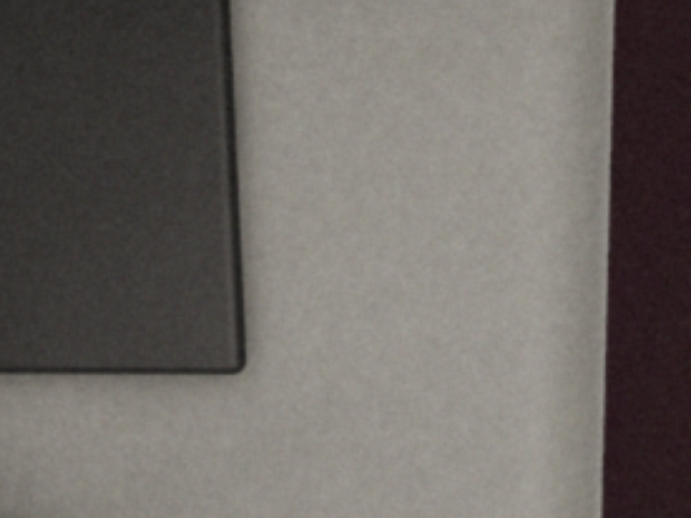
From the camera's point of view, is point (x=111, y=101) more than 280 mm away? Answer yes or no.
Yes
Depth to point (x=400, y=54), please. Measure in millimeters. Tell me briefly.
438 mm.
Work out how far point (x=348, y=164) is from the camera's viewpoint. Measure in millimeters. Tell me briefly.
Around 446 mm.
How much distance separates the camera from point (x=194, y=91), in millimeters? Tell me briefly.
Point (x=194, y=91) sits about 443 mm away.
